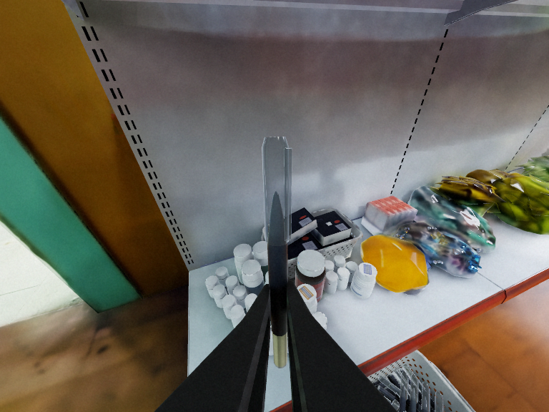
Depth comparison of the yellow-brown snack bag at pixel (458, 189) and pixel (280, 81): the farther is the yellow-brown snack bag at pixel (458, 189).
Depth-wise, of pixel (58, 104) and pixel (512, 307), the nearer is pixel (58, 104).
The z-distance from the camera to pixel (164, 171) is 381 mm.
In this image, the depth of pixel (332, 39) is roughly 366 mm.
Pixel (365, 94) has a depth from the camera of 448 mm.
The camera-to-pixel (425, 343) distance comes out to 390 mm.
